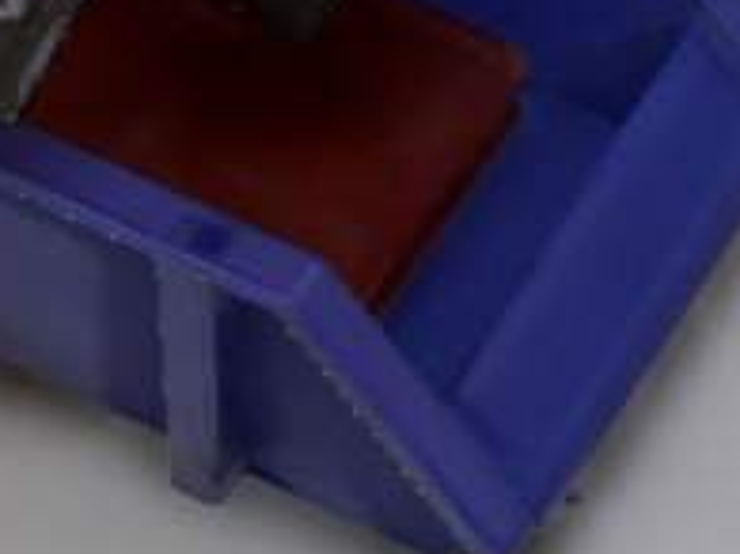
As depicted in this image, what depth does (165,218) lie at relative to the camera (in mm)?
893

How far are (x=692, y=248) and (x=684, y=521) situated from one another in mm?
49

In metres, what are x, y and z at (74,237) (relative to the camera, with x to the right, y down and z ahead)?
(-0.051, -0.007, 0.922)

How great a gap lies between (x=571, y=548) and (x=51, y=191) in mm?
120

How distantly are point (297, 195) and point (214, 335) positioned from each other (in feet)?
0.16

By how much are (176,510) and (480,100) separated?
0.303ft

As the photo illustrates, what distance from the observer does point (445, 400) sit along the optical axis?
0.91 meters

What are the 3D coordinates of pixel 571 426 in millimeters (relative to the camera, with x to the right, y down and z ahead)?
(35, 26, 924)

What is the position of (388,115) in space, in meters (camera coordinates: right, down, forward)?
(0.003, -0.029, 0.960)

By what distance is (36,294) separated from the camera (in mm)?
944

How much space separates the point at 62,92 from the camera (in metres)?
0.96

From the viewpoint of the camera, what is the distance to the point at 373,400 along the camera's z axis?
89.4 centimetres

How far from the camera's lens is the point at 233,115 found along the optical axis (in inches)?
37.72

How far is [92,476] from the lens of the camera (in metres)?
0.95

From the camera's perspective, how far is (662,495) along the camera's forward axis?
3.125 ft

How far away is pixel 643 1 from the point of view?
96.3cm

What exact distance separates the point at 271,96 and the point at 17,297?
0.06 metres
